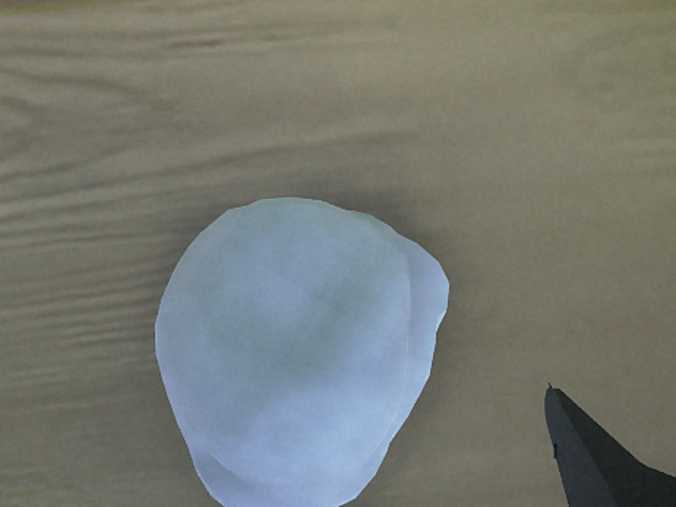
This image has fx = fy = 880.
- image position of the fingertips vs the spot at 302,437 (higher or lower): Higher
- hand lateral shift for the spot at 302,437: Right by 7 mm
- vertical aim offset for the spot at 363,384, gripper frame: Down by 16 mm
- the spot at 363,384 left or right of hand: Right
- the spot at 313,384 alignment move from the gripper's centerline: Right by 10 mm / down by 14 mm
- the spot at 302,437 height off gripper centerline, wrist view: Down by 25 mm
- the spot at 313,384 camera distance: 192 mm
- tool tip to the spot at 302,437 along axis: 7 mm
